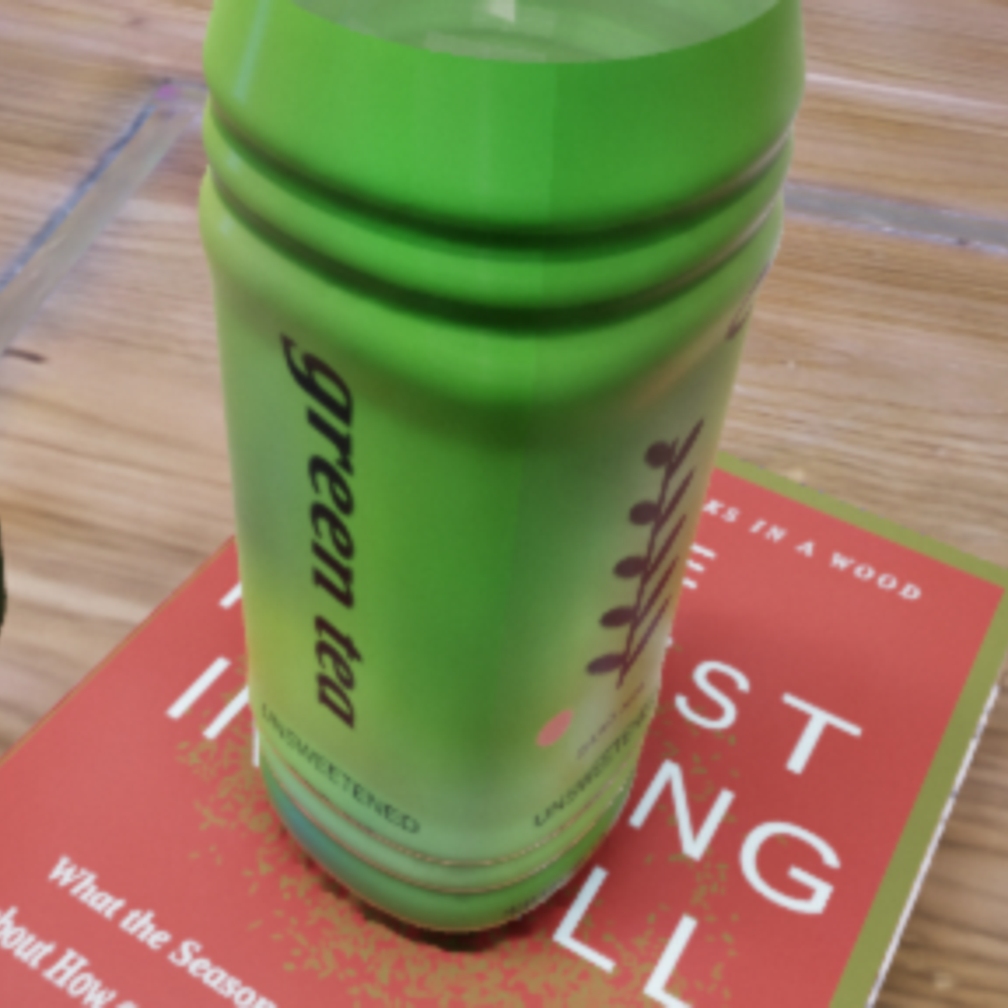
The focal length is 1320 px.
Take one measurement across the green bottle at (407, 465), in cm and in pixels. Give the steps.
True size ≈ 6.4 cm
Endpoints: (228, 465), (713, 465)
Size in the image = 713 − 228 = 485 px
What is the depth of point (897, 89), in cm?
54.1
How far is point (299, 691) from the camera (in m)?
0.20
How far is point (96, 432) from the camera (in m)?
0.37
